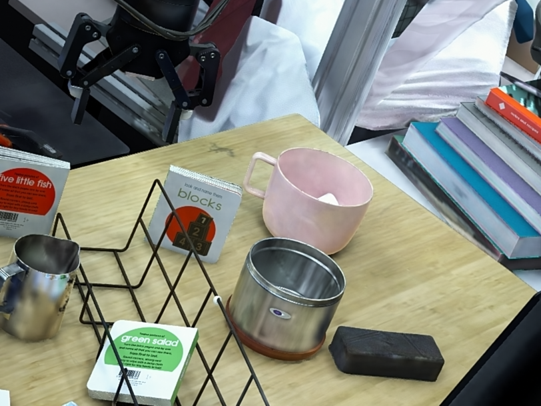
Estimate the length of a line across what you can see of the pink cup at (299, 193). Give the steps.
Real size ≈ 15.7 cm
Edge pixels: (245, 176), (365, 215)
Size in pixels = sqrt((365 - 245)^2 + (215 - 176)^2) = 126 px
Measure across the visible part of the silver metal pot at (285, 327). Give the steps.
Real size ≈ 11.2 cm
Edge pixels: (237, 280), (332, 318)
Size in pixels = sqrt((332 - 237)^2 + (318 - 280)^2) = 102 px
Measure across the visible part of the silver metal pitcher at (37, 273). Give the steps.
Real size ≈ 11.0 cm
Edge pixels: (18, 337), (49, 235)
Size in pixels = sqrt((49 - 18)^2 + (337 - 235)^2) = 107 px
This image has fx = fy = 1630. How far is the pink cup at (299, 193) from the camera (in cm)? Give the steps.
Depth = focal length * real size / size in pixels = 1630 * 15.7 / 126 = 203.1 cm
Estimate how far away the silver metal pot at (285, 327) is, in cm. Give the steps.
Depth = focal length * real size / size in pixels = 1630 * 11.2 / 102 = 179.0 cm
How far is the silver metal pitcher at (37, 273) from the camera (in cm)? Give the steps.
Depth = focal length * real size / size in pixels = 1630 * 11.0 / 107 = 167.6 cm
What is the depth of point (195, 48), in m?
1.57
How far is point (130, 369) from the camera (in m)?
1.64
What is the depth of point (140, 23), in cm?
151.6
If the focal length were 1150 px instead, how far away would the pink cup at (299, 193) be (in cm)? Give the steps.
Depth = focal length * real size / size in pixels = 1150 * 15.7 / 126 = 143.3 cm
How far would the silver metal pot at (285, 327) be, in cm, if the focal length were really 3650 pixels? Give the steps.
Depth = focal length * real size / size in pixels = 3650 * 11.2 / 102 = 400.8 cm
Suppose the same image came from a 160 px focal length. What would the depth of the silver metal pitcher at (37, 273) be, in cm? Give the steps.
Depth = focal length * real size / size in pixels = 160 * 11.0 / 107 = 16.4 cm
